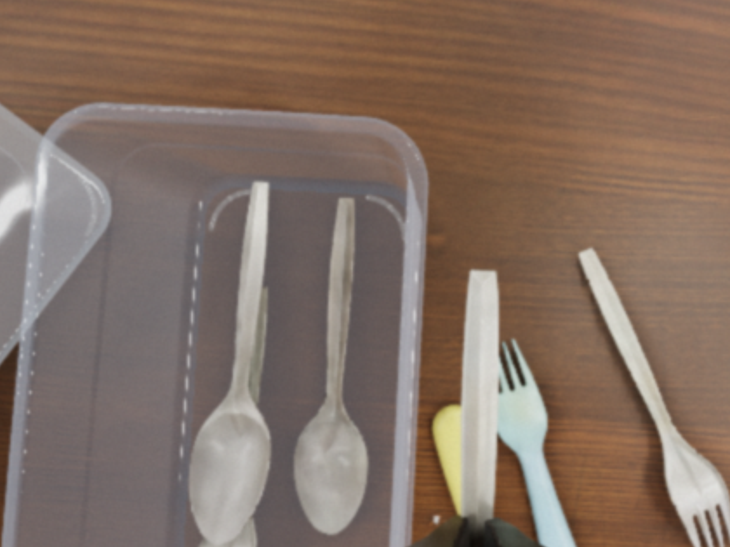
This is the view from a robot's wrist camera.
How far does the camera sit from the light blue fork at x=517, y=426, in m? ~0.276 metres
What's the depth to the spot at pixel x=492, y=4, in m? ~0.286 metres
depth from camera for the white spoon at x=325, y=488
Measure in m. ~0.290 metres
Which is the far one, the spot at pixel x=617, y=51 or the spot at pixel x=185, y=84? the spot at pixel x=185, y=84
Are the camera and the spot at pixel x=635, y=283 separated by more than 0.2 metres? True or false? true
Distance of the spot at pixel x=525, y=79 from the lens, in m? ~0.284 metres
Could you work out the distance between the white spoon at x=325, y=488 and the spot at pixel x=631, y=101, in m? ~0.246 metres
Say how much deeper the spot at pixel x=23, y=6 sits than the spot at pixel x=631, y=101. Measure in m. ~0.056 metres
